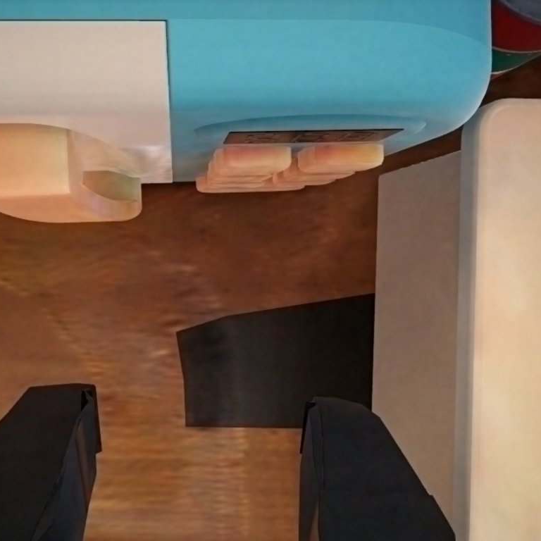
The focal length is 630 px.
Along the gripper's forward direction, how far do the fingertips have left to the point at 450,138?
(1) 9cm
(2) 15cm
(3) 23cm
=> 2
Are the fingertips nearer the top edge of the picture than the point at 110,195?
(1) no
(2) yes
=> 1
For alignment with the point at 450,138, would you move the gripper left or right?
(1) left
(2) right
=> 2
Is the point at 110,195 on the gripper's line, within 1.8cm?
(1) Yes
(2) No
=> 2
